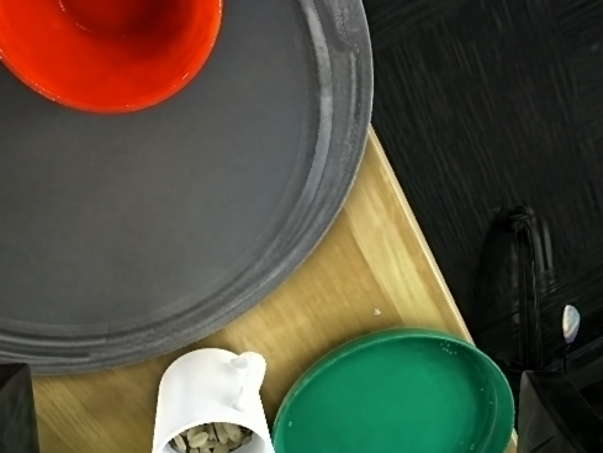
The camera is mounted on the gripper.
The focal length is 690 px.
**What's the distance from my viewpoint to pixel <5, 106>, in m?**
0.382

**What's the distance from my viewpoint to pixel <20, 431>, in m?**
0.120

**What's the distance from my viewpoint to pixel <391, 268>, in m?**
0.468

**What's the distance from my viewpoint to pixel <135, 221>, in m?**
0.421

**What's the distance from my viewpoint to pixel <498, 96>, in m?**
1.245

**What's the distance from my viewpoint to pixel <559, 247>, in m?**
1.402

